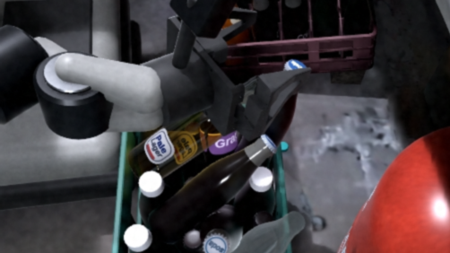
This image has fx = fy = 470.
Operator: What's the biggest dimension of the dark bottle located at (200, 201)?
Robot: 18.8 cm.
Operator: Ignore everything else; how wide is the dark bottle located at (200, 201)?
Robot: 5.3 cm.
